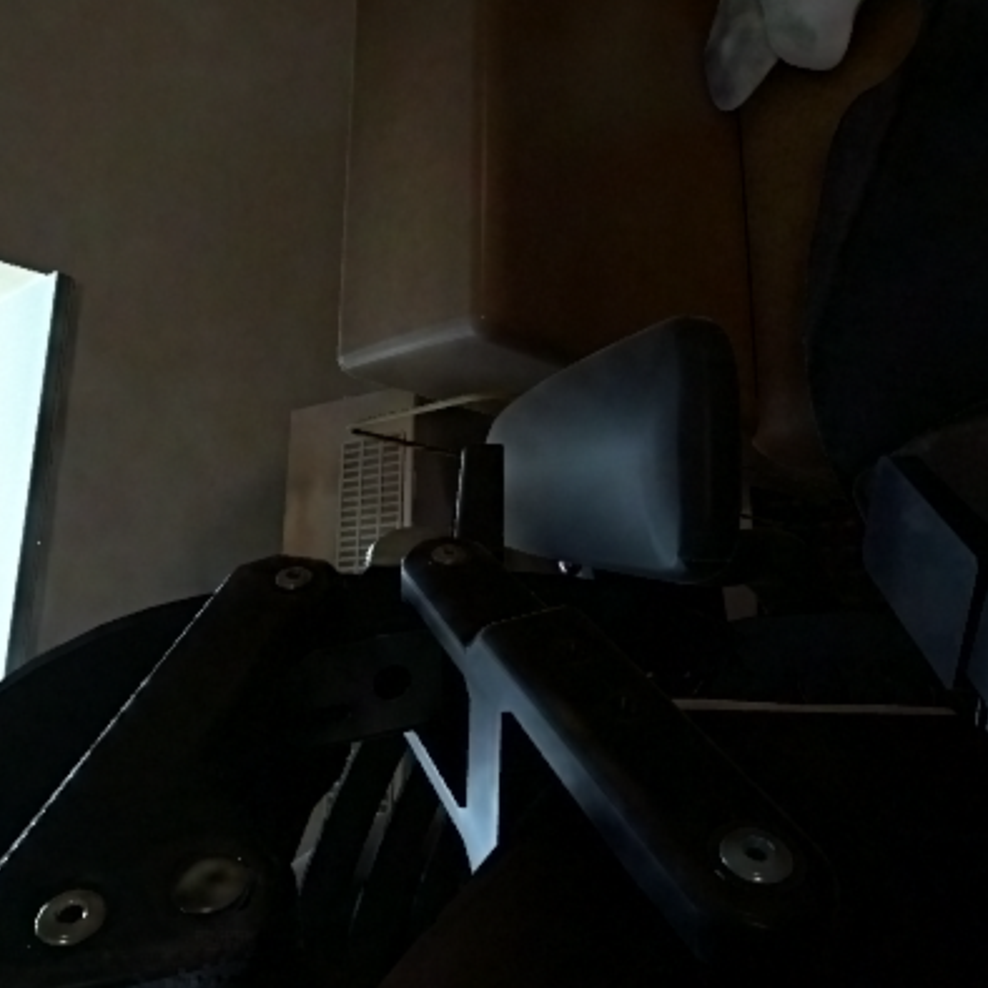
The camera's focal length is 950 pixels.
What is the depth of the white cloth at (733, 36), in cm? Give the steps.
Physical span ~ 4.2 cm
Endpoints: (707, 45), (766, 26)
Apparent span = sqrt((766 - 707)**2 + (45 - 26)**2) = 62 px
Depth = focal length * physical span / apparent span = 950 * 4.2 / 62 = 64.4 cm
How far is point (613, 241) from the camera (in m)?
0.503
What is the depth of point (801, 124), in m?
0.611
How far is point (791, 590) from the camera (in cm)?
55.9
